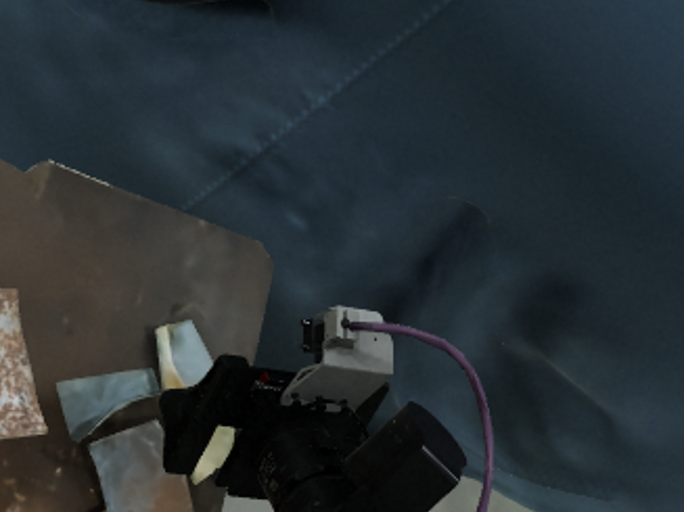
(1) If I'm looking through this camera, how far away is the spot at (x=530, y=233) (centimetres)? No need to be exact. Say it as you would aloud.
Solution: one hundred ninety-one centimetres
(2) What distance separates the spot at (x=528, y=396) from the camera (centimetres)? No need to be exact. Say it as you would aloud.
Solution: two hundred twelve centimetres
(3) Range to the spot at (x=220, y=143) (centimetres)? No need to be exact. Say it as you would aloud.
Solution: one hundred ninety-nine centimetres
